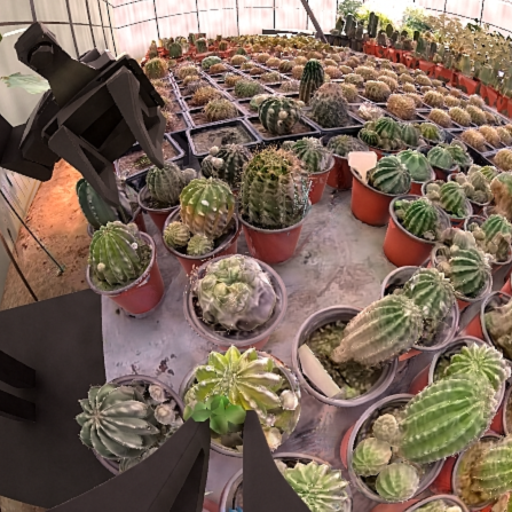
Q: What move in the plane at right angles to the fingers makes the tool tip face the pot at 410,451 head-on?
A: Right: 138 mm, down: 126 mm.
Q: What forward advance puts the fingertips level with the pot at 410,451?
A: 42 mm.
